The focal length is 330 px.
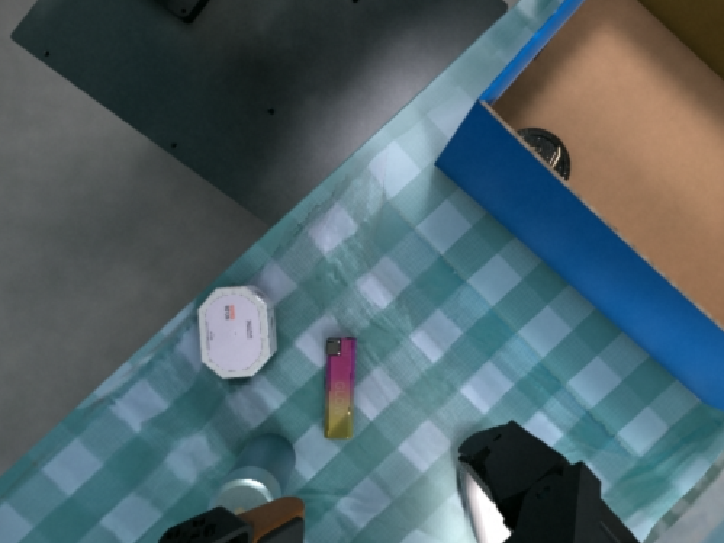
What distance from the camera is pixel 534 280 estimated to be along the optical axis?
27.3 cm

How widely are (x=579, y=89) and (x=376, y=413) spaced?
321 millimetres

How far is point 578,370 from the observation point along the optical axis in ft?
0.895

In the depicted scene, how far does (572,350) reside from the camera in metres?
0.273

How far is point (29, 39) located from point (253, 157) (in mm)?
386

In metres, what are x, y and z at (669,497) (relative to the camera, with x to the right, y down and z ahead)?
(0.268, 0.196, 0.272)

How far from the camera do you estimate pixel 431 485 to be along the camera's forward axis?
0.274m

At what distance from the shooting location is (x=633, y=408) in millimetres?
272

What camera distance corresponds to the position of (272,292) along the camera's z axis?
0.275 metres

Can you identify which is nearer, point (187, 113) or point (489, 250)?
point (489, 250)

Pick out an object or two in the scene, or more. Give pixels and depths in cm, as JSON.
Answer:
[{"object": "white octagonal container", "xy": [228, 315], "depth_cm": 25.2}, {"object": "teal cylinder", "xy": [276, 449], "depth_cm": 25.3}, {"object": "yellow pink lighter", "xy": [334, 391], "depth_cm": 26.6}]

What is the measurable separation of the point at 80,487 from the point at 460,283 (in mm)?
345

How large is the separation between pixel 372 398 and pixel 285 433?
76mm

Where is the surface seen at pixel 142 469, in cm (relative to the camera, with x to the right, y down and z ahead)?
(-17.3, 15.9, 27.6)

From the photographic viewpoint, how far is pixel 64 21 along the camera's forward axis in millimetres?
548

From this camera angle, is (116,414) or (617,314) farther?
(116,414)

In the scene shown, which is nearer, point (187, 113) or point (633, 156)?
point (633, 156)

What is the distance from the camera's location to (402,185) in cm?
27.4
